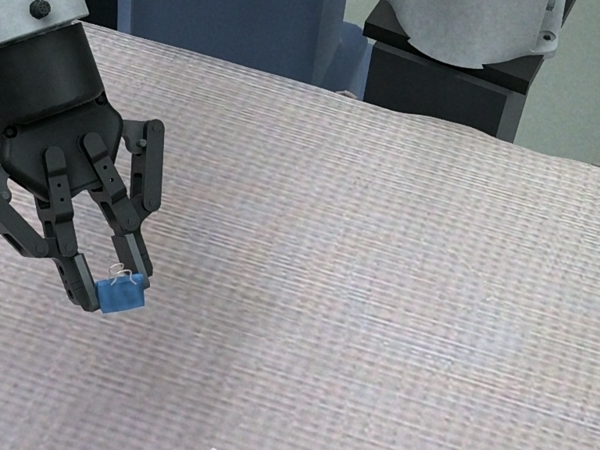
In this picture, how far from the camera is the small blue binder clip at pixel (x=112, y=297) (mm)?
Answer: 880 millimeters
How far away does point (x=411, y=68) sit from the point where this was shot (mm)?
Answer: 1366 millimeters
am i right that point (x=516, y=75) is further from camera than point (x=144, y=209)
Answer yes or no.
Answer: yes
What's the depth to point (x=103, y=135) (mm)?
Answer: 883 millimeters
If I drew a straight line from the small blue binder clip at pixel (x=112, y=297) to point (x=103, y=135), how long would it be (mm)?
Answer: 102 millimeters
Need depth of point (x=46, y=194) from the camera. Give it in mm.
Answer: 866 millimeters
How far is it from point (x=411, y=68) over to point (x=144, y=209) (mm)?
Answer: 529 millimeters
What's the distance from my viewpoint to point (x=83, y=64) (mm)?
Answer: 854 millimeters
